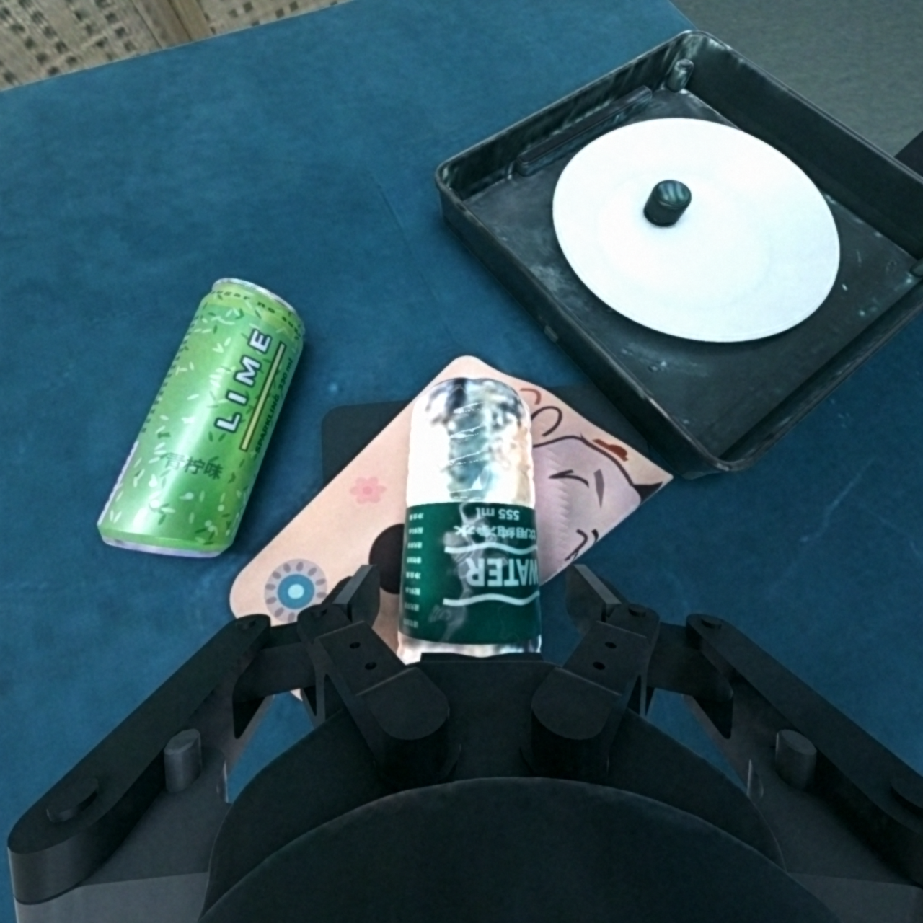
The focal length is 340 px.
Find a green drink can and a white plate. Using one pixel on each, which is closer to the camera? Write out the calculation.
Green drink can: at (187, 430), depth ≈ 16.4 cm
White plate: at (757, 212), depth ≈ 26.7 cm
Compare the depths: 16.4 < 26.7
Answer: green drink can
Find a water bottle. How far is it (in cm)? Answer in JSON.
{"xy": [476, 519], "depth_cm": 13.9}
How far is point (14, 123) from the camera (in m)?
0.292
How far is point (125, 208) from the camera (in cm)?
26.8
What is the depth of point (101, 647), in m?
0.186
